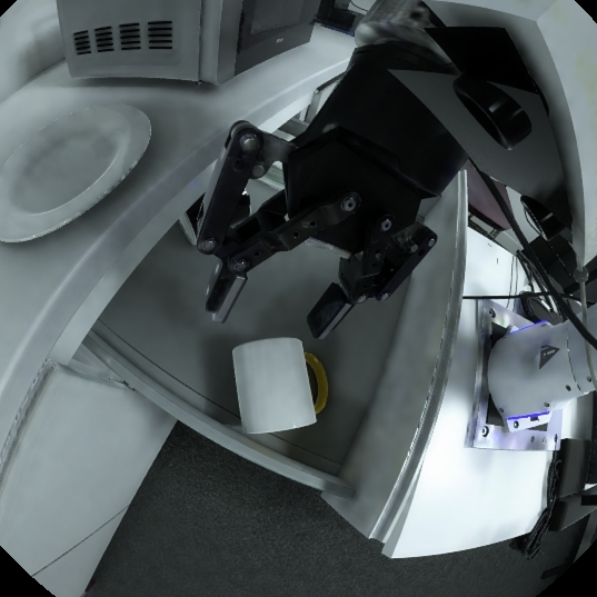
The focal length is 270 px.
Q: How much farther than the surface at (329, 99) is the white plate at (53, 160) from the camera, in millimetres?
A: 74 mm
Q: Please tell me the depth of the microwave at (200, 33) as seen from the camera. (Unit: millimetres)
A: 182 mm
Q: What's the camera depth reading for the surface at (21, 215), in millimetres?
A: 136 mm
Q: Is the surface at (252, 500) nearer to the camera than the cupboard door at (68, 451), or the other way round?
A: the cupboard door at (68, 451)
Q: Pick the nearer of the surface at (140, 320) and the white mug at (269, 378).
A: the white mug at (269, 378)
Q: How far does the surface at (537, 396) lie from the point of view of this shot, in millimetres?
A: 258 mm
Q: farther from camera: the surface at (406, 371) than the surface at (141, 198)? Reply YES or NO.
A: YES
